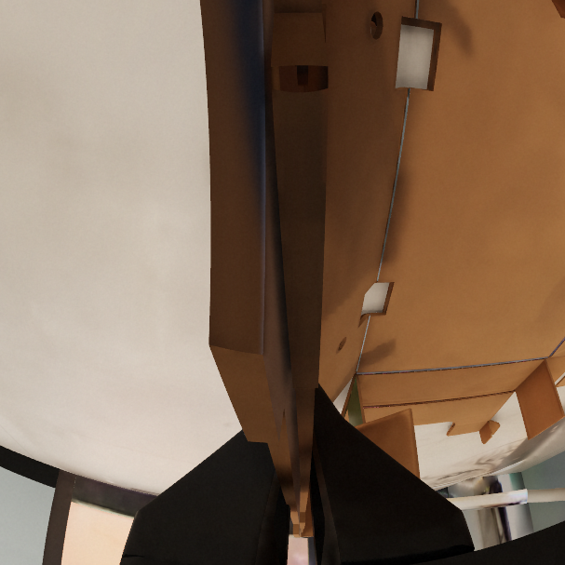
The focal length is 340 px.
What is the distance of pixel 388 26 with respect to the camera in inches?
4.15

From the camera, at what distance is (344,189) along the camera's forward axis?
0.138 metres

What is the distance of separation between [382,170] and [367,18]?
8.0 cm

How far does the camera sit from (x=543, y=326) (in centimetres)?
27.1

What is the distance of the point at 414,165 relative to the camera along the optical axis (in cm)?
17.2

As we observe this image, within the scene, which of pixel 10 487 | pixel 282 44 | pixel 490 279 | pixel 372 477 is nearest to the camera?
pixel 282 44

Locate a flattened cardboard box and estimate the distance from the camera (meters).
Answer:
(308, 168), 0.018 meters

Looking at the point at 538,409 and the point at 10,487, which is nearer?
the point at 538,409

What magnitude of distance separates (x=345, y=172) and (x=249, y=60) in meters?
0.115

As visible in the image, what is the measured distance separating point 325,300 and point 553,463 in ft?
4.130

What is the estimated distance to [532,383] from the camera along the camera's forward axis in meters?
0.335

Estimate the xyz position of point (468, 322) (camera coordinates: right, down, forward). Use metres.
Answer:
(0.163, 0.034, 0.267)

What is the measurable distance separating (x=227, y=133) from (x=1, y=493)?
1.480 m

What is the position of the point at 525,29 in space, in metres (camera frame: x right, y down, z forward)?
(0.120, -0.131, 0.107)

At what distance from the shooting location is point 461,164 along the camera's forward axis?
0.169 metres

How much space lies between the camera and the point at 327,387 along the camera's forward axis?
0.260 meters

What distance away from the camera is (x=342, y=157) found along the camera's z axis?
12.4 cm

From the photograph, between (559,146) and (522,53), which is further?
(559,146)
